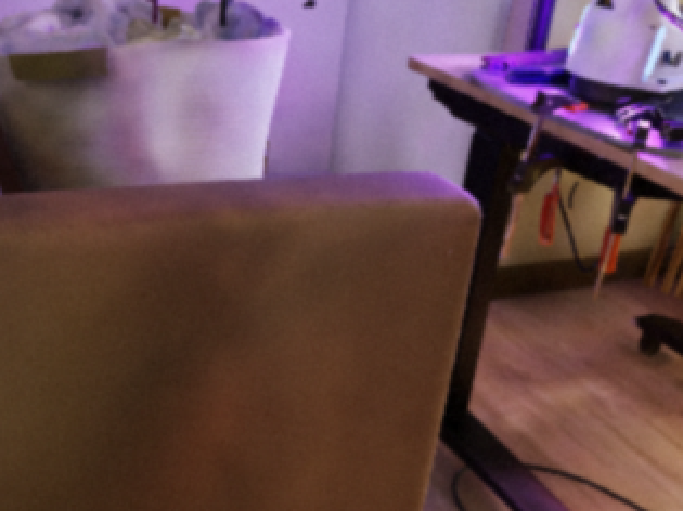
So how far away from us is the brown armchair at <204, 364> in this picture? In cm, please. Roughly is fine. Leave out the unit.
96
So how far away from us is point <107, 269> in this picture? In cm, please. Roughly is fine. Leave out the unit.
86
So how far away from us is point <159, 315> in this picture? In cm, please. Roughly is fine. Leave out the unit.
91
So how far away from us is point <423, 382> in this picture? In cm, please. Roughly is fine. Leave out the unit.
113
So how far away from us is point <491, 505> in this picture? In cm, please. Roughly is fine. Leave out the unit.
160
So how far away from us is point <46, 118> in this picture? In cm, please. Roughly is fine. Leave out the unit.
108
